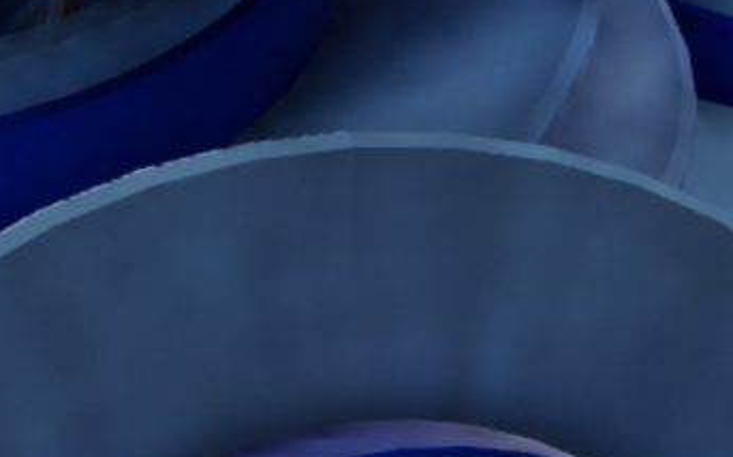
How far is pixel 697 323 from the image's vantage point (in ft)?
0.658

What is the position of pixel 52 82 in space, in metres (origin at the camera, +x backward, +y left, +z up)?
(-0.203, 0.028, 0.013)

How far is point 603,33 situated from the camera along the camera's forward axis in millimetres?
263

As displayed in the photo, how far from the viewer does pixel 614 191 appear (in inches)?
7.70

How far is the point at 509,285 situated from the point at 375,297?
12 mm

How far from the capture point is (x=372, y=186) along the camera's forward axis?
0.622 feet

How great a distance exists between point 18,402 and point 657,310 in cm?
5.6

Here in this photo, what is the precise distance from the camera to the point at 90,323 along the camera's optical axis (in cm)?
18.4

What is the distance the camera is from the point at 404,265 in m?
0.192

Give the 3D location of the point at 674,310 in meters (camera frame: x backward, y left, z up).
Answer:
(-0.200, -0.027, -0.007)

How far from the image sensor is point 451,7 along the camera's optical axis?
0.232 m

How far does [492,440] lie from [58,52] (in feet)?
0.171

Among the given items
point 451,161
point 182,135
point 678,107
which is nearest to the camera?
point 451,161

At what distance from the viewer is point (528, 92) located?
0.219 m

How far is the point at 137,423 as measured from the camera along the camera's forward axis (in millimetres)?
187

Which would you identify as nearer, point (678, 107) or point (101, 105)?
point (101, 105)

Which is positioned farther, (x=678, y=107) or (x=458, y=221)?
(x=678, y=107)

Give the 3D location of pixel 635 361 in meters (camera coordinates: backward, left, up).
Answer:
(-0.200, -0.024, -0.012)

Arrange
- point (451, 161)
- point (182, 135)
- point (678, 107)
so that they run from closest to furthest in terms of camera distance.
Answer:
1. point (451, 161)
2. point (182, 135)
3. point (678, 107)

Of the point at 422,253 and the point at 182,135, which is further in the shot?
the point at 182,135

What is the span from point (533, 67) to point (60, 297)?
0.060 metres

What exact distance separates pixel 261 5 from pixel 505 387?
0.149ft
